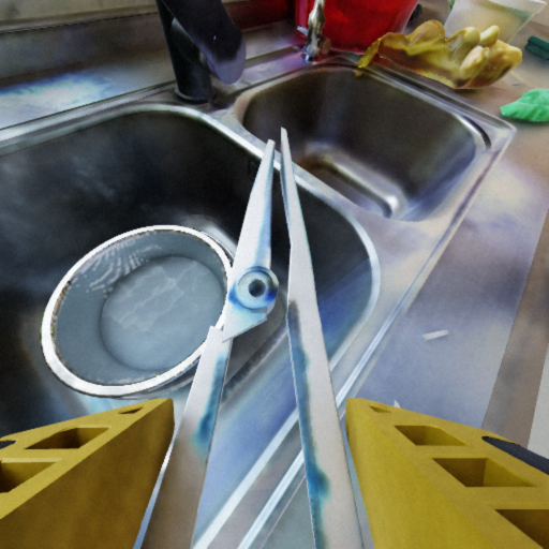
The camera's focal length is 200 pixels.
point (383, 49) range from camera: 351mm
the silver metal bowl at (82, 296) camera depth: 233mm
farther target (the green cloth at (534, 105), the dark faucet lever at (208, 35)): The green cloth
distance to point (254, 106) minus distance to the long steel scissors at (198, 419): 229mm
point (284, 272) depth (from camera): 323mm
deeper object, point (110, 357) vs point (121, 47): Point (121, 47)
